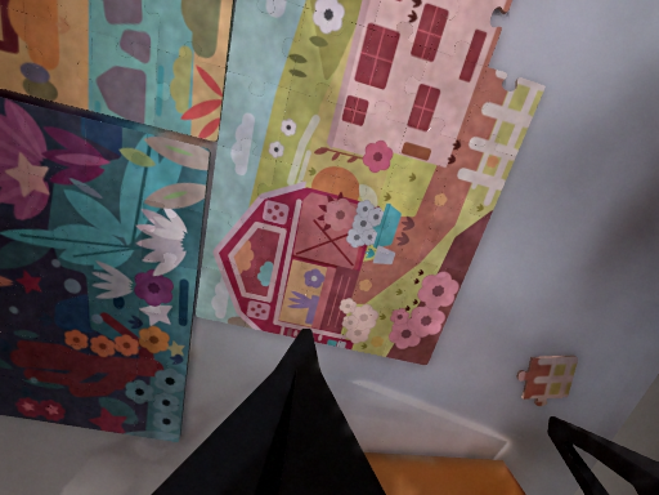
The colourful jigsaw puzzle at (349, 264) is at a depth of 21.0 cm.
The z-distance from the camera to pixel (305, 371) is 7.5 cm.
The range from the camera to pixel (393, 94) is 17.7 cm.
Between pixel (131, 429) and pixel (278, 89), the greater distance from the camera belongs to pixel (131, 429).
From the camera's viewpoint, the farther of pixel (612, 291) and pixel (377, 124) is pixel (612, 291).
distance from the colourful jigsaw puzzle at (349, 264) to pixel (131, 429) is roughly 29.4 cm
Judging by eye, pixel (413, 146) is 18.6 cm from the camera.
